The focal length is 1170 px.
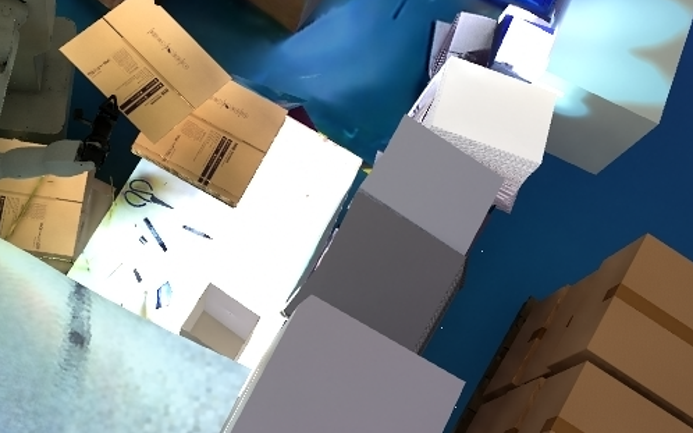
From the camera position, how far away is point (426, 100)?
4642 mm

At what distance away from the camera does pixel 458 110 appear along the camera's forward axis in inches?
168.93

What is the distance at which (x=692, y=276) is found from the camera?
149.71 inches

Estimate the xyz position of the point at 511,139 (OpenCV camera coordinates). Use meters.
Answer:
(0.608, -0.282, 4.297)

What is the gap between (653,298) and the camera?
3752mm

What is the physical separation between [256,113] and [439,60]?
103.9 centimetres

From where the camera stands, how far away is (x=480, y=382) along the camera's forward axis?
15.698 ft

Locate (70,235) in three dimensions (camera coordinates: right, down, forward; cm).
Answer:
(-100.0, 7.1, 422.3)

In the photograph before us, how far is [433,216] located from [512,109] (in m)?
0.609

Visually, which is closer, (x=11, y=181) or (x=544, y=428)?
(x=544, y=428)

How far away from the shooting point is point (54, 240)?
420.8 centimetres

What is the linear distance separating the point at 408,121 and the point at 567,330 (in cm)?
91.9

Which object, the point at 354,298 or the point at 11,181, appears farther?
the point at 11,181

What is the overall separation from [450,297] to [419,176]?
1.426 feet

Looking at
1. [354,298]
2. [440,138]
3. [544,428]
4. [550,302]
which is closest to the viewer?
[544,428]

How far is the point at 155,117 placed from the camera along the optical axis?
387.6 cm

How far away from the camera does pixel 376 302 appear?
3.872 meters
